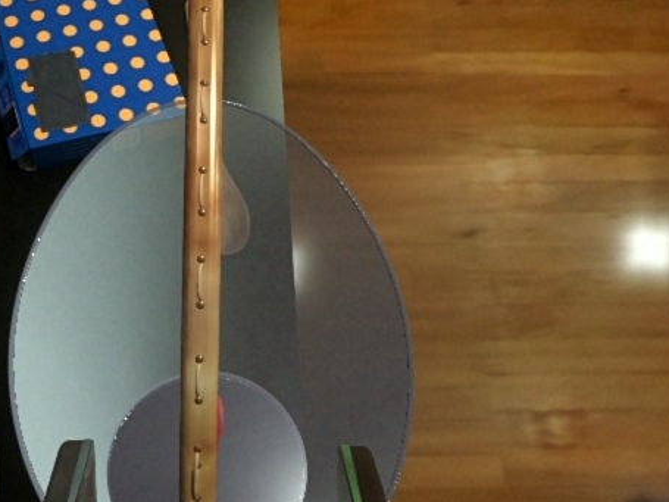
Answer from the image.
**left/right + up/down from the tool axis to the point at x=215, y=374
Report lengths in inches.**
0.0 inches left, then 0.8 inches up

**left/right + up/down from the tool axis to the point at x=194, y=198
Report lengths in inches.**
0.2 inches left, then 2.1 inches up

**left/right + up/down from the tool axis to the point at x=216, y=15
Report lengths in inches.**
0.0 inches right, then 3.5 inches up

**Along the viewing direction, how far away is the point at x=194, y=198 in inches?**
~6.8 inches

